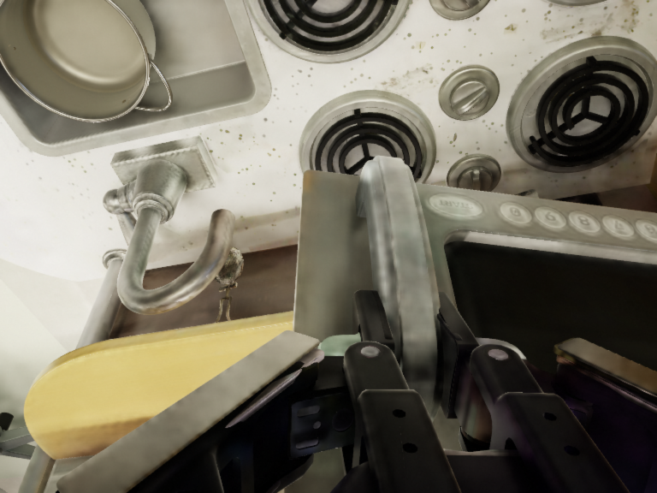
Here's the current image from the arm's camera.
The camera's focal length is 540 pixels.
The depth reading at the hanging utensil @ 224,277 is five hundred thirty-five millimetres.
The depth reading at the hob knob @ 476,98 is four hundred seventy-two millimetres.
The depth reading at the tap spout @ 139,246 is four hundred fifty millimetres.
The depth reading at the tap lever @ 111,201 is five hundred thirteen millimetres.
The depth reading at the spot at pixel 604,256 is two hundred forty-two millimetres.
